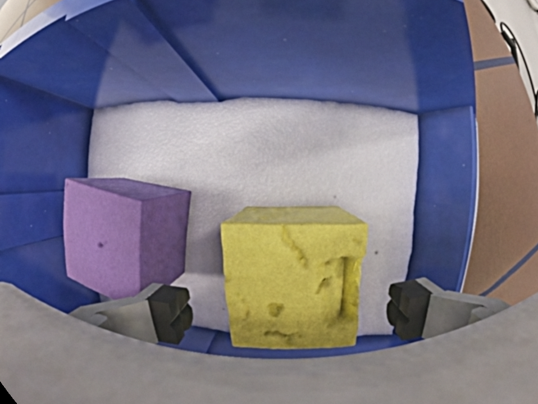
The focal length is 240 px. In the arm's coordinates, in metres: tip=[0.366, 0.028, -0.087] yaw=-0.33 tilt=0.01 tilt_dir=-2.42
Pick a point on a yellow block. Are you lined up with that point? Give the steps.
Yellow block: at (260, 274)
Spot straight below the gripper: (289, 295)
Gap right in the picture ≈ -0.011 m
Gap up in the picture ≈ 0.010 m
Picture right, in the arm's axes = (cos(yaw), sin(yaw)) = (cos(-0.33), sin(-0.33)) = (0.946, -0.324)
Picture up, in the arm's axes = (-sin(yaw), cos(yaw)) = (0.324, 0.946)
Move = gap right × picture right + gap up × picture up = -0.011 × (0.946, -0.324) + 0.010 × (0.324, 0.946) = (-0.007, 0.013) m
Target = tip + move = (0.366, 0.028) + (-0.007, 0.013) = (0.359, 0.041) m
Length of the move = √((-0.007)² + 0.013²) = 0.015 m
Lined up (within 0.02 m)? 0.015 < 0.02, so yes
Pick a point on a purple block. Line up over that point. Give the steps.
Purple block: at (145, 230)
Spot straight below the gripper: (289, 295)
Gap right in the picture ≈ -0.066 m
Gap up in the picture ≈ 0.026 m
Picture right, in the arm's axes = (cos(yaw), sin(yaw)) = (cos(-0.33), sin(-0.33)) = (0.946, -0.324)
Picture up, in the arm's axes = (-sin(yaw), cos(yaw)) = (0.324, 0.946)
Move = gap right × picture right + gap up × picture up = -0.066 × (0.946, -0.324) + 0.026 × (0.324, 0.946) = (-0.054, 0.046) m
Target = tip + move = (0.366, 0.028) + (-0.054, 0.046) = (0.312, 0.074) m
Length of the move = √((-0.054)² + 0.046²) = 0.071 m
Lined up to begin with (within 0.02 m)? 0.071 ≥ 0.02, so no
